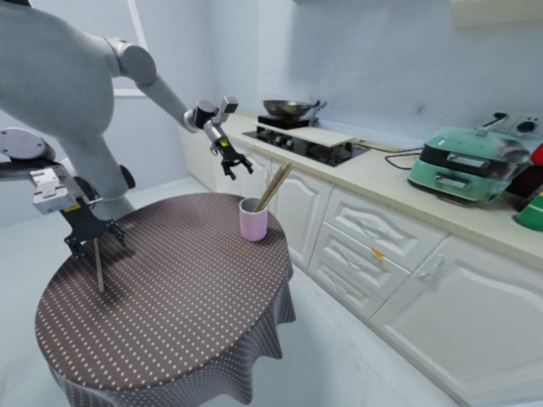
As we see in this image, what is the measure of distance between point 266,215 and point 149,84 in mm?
664

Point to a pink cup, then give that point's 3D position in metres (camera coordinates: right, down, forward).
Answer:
[249,220], at (-0.063, 0.049, 0.483)

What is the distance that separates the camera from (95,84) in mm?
482

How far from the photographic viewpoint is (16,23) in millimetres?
361

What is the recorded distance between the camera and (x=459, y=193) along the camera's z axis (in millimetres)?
596

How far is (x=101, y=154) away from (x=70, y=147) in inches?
2.72

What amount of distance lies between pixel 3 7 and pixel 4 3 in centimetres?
1.8

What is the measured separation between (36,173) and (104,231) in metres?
0.161

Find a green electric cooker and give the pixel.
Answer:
(466, 167)

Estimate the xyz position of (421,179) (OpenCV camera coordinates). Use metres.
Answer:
(0.579, -0.091, 0.653)

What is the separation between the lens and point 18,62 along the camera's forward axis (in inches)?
14.68

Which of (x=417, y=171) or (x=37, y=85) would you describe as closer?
(x=37, y=85)

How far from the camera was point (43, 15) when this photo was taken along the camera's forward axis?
0.395 meters

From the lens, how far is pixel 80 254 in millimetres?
392

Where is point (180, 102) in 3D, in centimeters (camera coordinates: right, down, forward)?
(-40.7, -45.1, 75.9)

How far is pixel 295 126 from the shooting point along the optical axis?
1.116 m

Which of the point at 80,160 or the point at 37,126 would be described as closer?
the point at 37,126

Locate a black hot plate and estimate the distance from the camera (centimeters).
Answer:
(293, 124), 109.1 centimeters

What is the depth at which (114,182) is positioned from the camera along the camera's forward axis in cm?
63.0

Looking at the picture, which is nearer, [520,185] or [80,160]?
[80,160]

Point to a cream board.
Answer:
[331,139]

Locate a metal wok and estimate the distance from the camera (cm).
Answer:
[280,113], 105.6 cm
